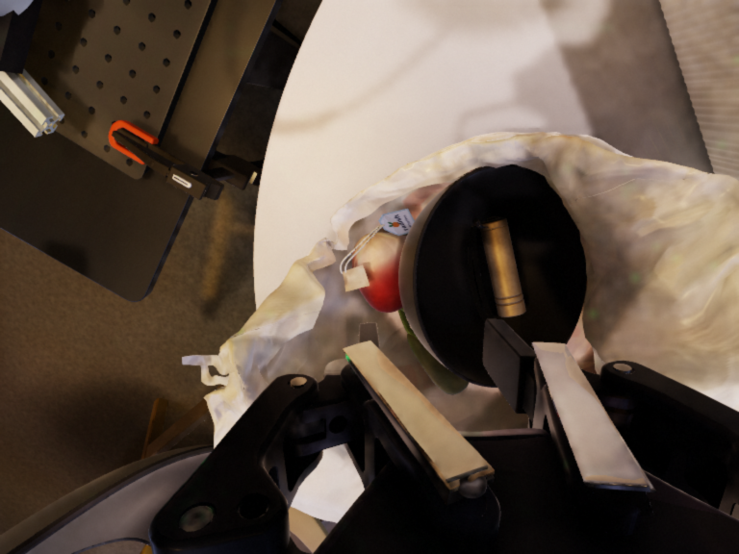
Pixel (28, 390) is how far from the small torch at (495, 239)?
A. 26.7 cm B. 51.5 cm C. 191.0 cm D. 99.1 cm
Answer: C.
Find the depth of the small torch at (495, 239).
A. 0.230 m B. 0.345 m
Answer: B.
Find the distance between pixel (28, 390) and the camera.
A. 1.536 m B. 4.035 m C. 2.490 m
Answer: A.
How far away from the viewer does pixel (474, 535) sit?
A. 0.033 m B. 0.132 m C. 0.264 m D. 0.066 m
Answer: D.
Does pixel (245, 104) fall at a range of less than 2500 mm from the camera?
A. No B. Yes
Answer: B.
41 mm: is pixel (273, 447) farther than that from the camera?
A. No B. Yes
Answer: B.
